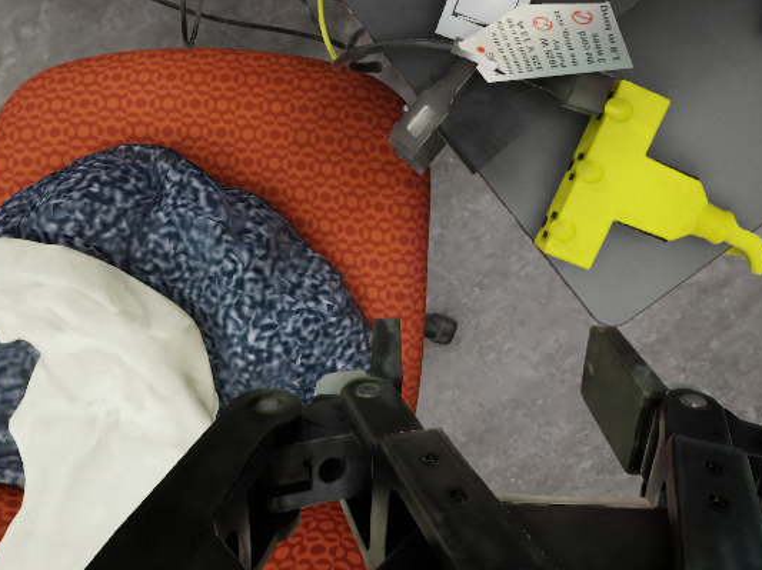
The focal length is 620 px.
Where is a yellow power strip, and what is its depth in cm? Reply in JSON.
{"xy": [614, 143], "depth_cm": 36.1}
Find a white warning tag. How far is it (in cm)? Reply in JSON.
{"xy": [502, 49], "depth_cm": 34.3}
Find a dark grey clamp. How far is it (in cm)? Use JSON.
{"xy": [429, 107], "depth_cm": 36.0}
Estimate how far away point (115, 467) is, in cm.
50.2
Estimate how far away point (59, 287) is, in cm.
50.3
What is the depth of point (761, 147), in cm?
39.2
